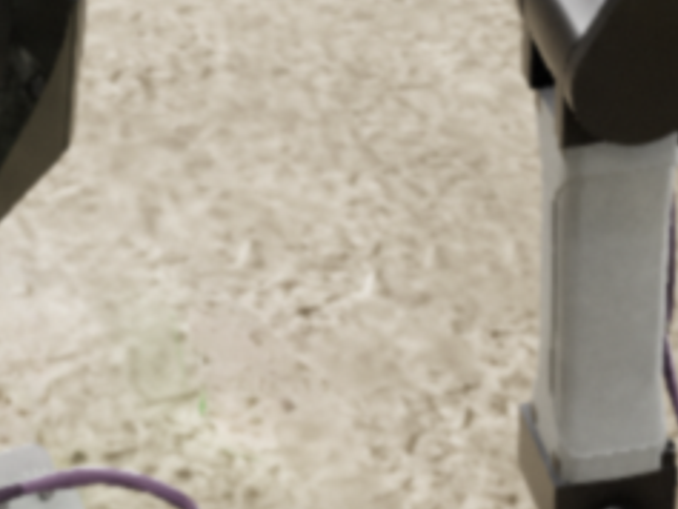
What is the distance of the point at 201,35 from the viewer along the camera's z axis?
177.4cm

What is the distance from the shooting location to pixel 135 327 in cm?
143.4

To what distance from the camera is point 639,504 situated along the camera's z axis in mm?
1160

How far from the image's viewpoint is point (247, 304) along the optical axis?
148.2 centimetres

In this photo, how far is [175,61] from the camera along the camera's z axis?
1731mm

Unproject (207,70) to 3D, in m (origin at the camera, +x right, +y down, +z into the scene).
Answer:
(-0.096, -0.135, 1.730)

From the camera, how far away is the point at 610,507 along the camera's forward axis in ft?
3.798

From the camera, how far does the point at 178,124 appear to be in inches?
65.12

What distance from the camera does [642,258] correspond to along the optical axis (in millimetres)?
1085

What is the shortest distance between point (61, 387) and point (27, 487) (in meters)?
0.537

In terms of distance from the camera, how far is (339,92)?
1.745 meters

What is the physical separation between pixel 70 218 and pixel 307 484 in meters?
0.283

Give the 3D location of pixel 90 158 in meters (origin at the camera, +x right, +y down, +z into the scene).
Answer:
(-0.168, -0.065, 1.589)

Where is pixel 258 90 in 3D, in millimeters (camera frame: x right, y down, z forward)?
(-58, -120, 1722)

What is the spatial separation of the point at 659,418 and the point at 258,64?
0.688 m
